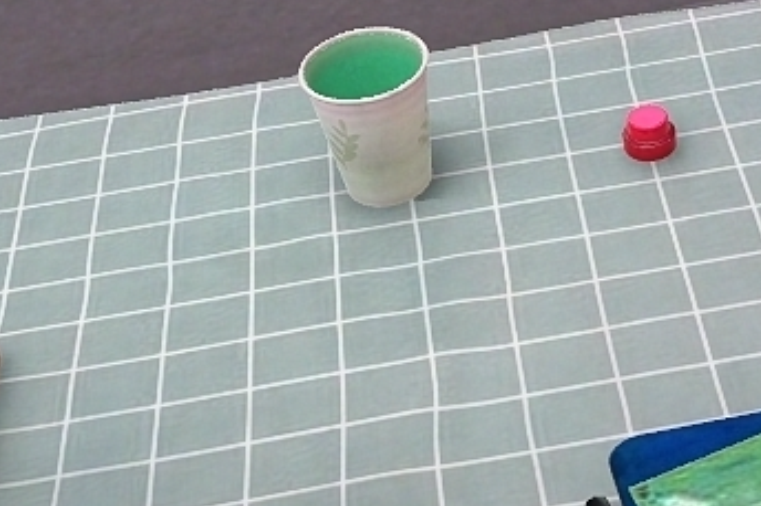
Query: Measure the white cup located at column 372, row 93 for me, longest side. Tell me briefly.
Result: around 0.102 m
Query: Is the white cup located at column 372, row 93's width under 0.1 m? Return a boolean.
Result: true
